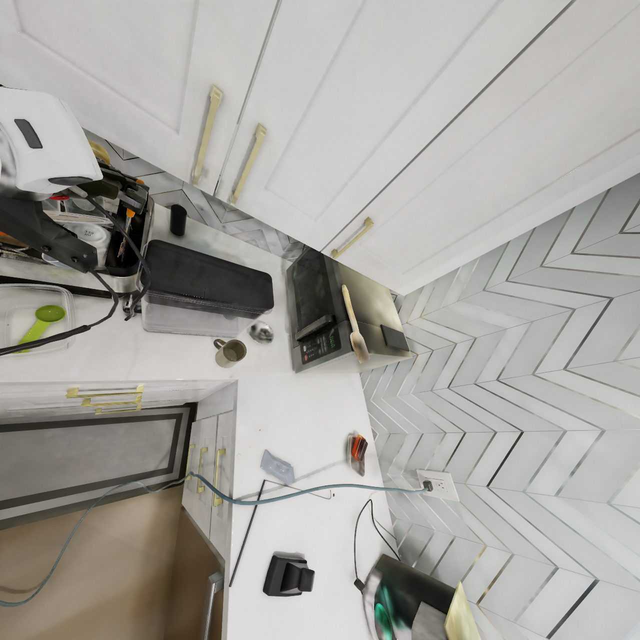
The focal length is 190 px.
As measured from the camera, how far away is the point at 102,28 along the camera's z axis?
23.3 centimetres

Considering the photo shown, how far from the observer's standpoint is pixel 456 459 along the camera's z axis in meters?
0.691

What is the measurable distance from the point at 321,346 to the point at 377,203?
1.497 ft

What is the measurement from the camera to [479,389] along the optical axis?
2.221 ft

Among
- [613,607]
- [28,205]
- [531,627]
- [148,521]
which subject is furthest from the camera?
[148,521]

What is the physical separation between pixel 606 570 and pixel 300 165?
1.143 m

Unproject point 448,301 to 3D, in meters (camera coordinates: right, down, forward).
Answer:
(0.534, -0.076, 0.800)

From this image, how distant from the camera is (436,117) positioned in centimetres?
34.9

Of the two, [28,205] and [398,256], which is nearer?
[28,205]

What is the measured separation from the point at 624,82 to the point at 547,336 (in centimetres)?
54.8

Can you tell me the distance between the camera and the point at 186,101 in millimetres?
290

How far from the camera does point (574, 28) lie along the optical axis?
279 mm

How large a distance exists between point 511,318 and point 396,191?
22.80 inches

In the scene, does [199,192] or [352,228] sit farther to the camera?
[199,192]

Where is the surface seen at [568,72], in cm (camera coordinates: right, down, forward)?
(41.5, -41.4, 32.2)

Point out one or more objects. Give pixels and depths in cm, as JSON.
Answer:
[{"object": "cabinet door", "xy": [567, 71], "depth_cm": 32.1}, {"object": "drawer", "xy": [207, 434], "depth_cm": 84.6}, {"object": "pale yellow slab", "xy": [463, 625], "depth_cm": 51.8}, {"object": "black lid", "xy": [167, 258], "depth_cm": 41.0}, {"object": "plastic container", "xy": [195, 321], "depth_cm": 53.0}]

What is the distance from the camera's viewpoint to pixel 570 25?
27.6 cm

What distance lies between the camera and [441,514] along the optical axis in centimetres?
69.4
